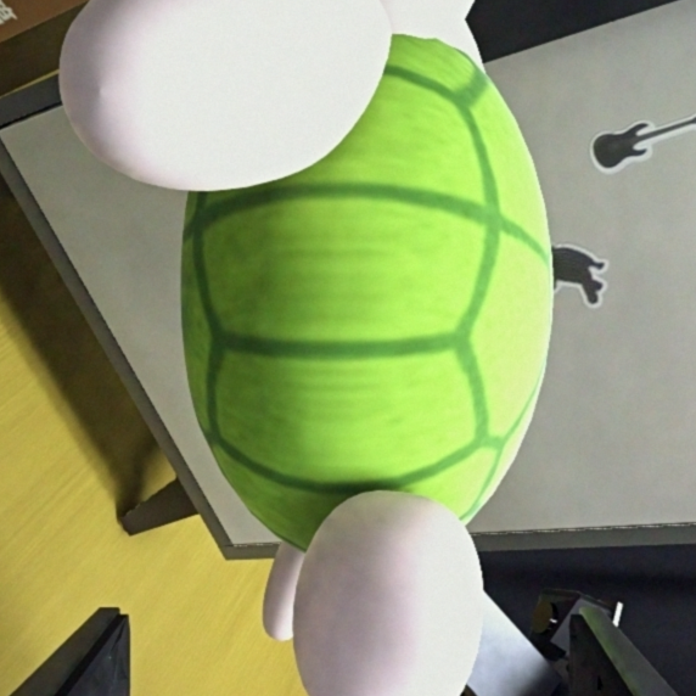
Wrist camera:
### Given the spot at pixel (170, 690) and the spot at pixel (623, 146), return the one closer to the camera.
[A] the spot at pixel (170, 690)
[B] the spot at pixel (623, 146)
B

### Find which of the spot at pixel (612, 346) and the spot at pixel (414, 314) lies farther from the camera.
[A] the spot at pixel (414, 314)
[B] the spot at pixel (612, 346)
B

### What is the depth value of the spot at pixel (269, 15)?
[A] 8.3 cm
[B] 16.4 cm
B

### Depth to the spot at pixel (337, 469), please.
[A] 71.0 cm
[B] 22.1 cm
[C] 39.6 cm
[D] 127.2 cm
B

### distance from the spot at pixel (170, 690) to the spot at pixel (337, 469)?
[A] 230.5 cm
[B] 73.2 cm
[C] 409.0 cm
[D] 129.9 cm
B

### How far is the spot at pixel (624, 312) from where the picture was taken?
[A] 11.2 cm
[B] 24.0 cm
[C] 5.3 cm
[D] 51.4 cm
D

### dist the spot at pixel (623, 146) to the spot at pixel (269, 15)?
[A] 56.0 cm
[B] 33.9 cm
B

